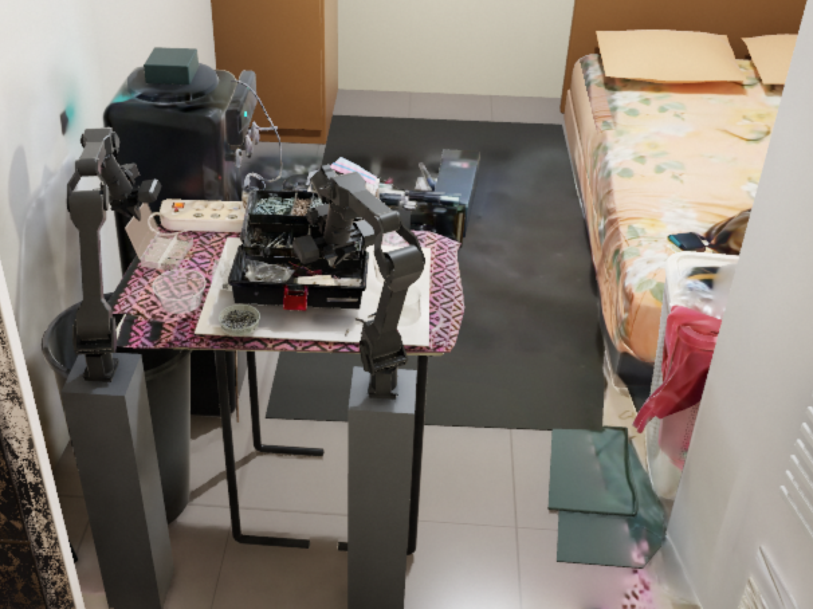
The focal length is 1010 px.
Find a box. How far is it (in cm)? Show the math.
Location: (185, 62)
Edges: (143, 65), (198, 65)
Size in the image = 198 - 143 = 55 px
Real size ≈ 15.2 cm
Depth = focal length * real size / size in the image = 1010 * 15.2 / 55 = 279.1 cm
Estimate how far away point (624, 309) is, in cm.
324.1
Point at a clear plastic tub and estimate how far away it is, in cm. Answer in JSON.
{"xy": [179, 298], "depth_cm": 241.3}
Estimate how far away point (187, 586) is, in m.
2.676
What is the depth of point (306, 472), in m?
3.007
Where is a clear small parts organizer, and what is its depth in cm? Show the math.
Location: (141, 232)
Edges: (128, 223), (180, 262)
Size in the image = sqrt((180 - 128)^2 + (262 - 223)^2) = 65 px
Real size ≈ 15.9 cm
Depth = focal length * real size / size in the image = 1010 * 15.9 / 65 = 247.1 cm
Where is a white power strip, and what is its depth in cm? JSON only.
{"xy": [176, 211], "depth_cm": 264.7}
